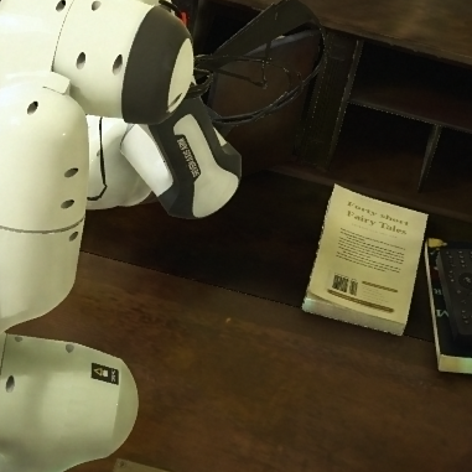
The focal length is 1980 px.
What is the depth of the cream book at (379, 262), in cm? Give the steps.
True size ≈ 12.6 cm
Edge pixels: (318, 247), (416, 272)
Size in the image = √((416 − 318)² + (272 − 247)²) = 101 px
Distance = focal length × true size ÷ size in the image = 1980 × 12.6 ÷ 101 = 247.0 cm
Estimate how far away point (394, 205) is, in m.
2.56
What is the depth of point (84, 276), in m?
2.38
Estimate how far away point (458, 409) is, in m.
2.36
